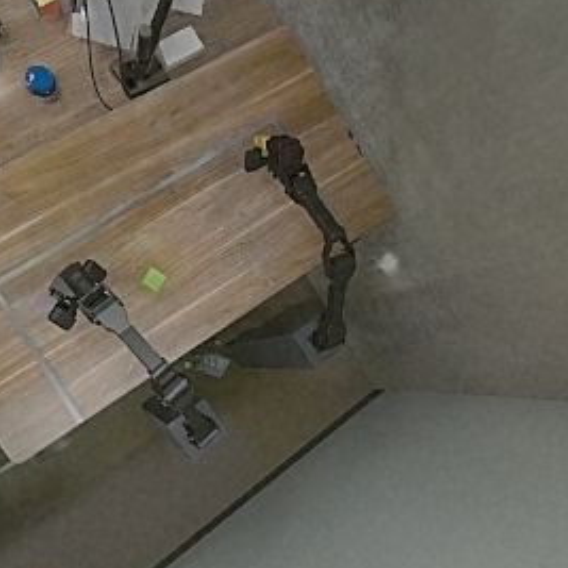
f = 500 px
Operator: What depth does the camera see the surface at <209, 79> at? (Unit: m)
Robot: 1.69 m.
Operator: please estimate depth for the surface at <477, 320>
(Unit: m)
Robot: 1.84 m.
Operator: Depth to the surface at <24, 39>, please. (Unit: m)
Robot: 1.53 m.
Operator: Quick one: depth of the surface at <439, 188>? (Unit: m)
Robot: 1.68 m.
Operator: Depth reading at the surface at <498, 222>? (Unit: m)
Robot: 1.57 m.
